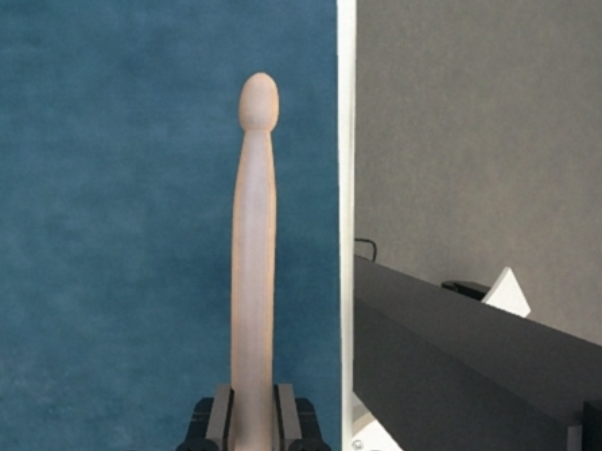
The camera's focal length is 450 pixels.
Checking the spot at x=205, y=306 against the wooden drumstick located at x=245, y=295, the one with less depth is the wooden drumstick located at x=245, y=295.
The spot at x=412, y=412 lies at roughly 47 cm from the camera.
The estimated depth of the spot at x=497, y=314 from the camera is 53 cm.
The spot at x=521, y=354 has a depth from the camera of 40 cm.
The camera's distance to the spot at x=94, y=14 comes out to 20 cm.
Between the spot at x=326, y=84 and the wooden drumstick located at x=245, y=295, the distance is 12 cm.
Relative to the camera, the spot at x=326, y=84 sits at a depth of 22 cm.
